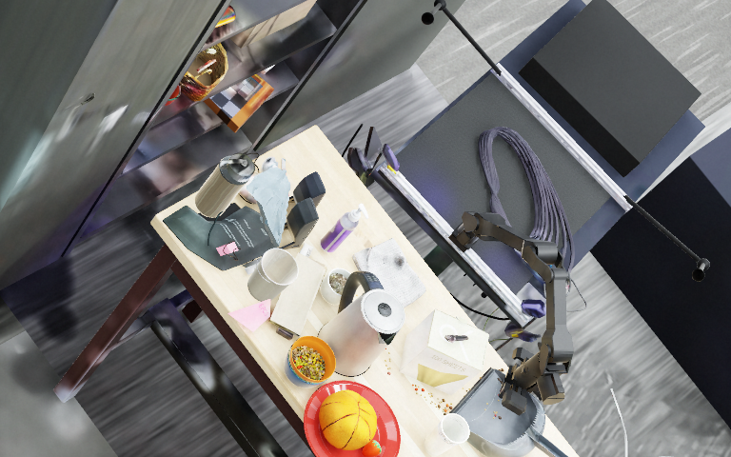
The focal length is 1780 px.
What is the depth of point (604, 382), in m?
6.035
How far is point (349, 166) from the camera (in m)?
4.840
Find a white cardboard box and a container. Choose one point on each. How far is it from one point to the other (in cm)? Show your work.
White cardboard box: at (438, 367), depth ≈ 442.1 cm
Container: at (265, 277), depth ≈ 429.4 cm
Offset across the image ≈ 48.2 cm
Depth offset = 442.1 − 429.4 = 12.7 cm
Distance = √(offset across the image² + depth offset²) = √(48.2² + 12.7²) = 49.8 cm
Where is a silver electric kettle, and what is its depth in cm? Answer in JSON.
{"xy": [353, 352], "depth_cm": 430.8}
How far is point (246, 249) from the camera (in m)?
4.407
